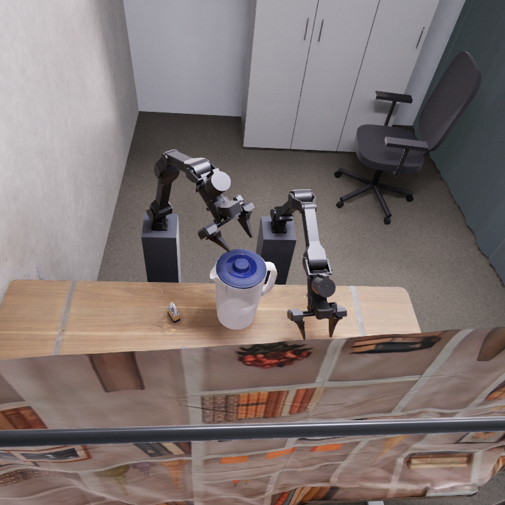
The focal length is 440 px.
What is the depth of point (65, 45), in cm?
206.3
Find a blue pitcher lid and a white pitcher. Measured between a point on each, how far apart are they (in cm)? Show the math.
Blue pitcher lid: pixel (233, 268), depth ≈ 134.8 cm
White pitcher: pixel (228, 306), depth ≈ 140.0 cm
Difference across the image ≈ 12.6 cm
Depth difference = 140.0 - 134.8 = 5.2 cm
Distance = √(difference across the image² + depth difference²) = √(12.6² + 5.2²) = 13.6 cm
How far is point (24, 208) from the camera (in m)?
1.664
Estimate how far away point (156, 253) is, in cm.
184.3
